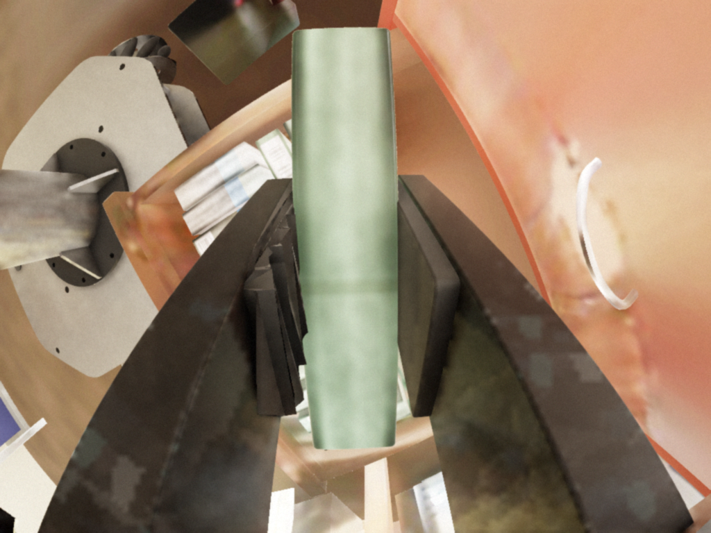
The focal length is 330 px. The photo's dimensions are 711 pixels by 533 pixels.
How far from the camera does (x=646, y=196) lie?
8.1cm

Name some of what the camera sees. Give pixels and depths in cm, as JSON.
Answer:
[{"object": "white packet", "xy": [240, 162], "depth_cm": 22.3}, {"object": "slim green box", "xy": [327, 83], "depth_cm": 5.5}]

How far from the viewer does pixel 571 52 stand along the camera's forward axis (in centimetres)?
7.8

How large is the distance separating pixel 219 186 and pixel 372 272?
0.205 metres

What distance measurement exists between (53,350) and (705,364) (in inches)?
33.38

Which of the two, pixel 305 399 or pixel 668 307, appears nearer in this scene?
pixel 668 307

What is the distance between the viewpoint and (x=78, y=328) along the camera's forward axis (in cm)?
43.9

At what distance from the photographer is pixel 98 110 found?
376mm

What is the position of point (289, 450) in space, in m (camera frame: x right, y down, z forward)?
(-0.058, 0.162, 0.252)

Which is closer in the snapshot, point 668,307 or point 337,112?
point 337,112

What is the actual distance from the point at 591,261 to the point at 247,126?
0.223 metres

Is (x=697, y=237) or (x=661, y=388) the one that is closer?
(x=697, y=237)

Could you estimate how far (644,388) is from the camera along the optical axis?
0.121 m

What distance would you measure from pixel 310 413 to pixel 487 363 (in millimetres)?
51

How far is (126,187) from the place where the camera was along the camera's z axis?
39.7 centimetres

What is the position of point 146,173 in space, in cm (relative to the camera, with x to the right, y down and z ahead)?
(-30.8, -13.8, 40.1)

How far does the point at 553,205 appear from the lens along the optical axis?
14.8cm

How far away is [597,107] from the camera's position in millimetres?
83
